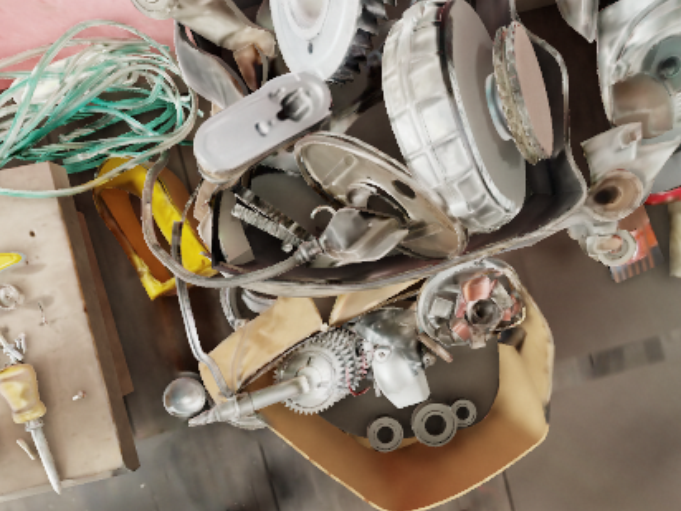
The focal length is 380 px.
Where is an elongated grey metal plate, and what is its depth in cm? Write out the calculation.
Pixel: (253, 133)
Endpoints: (197, 163), (325, 83)
Size in pixels = sqrt((325 - 197)**2 + (163 - 83)**2) = 151 px
Real size ~ 12.3 cm
Distance from the camera = focal length * real size / size in pixels = 380 * 12.3 / 151 = 31.0 cm
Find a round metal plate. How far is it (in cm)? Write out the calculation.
Pixel: (344, 162)
Endpoints: (299, 140), (462, 249)
Size in pixels = sqrt((462 - 299)**2 + (249 - 140)**2) = 196 px
Real size ~ 15.7 cm
Distance from the camera = focal length * real size / size in pixels = 380 * 15.7 / 196 = 30.4 cm
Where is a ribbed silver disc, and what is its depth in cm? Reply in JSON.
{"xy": [455, 66], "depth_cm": 23.6}
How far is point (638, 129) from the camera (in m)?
0.358
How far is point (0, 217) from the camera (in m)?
0.403
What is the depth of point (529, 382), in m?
0.426
